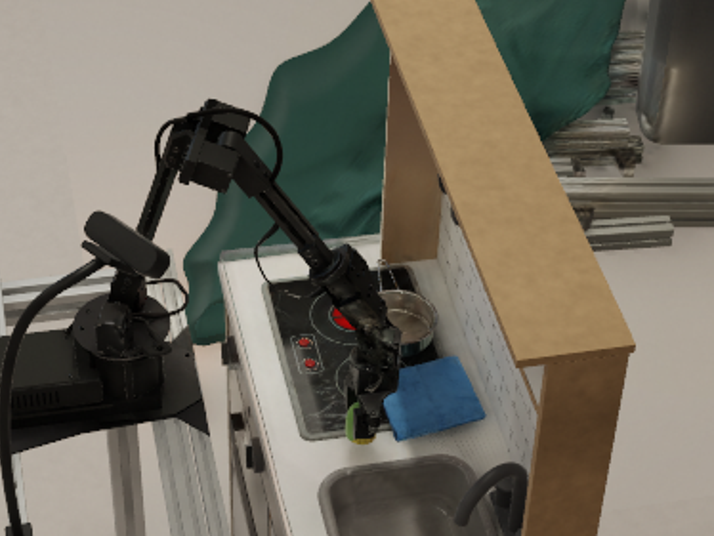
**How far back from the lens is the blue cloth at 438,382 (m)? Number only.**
2.17

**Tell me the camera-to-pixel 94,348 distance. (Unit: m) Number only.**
2.00

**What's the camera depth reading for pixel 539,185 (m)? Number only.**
1.80

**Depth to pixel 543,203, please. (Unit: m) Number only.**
1.78

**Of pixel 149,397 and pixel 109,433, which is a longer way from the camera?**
pixel 109,433

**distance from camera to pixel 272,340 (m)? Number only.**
2.23

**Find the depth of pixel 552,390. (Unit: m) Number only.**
1.65

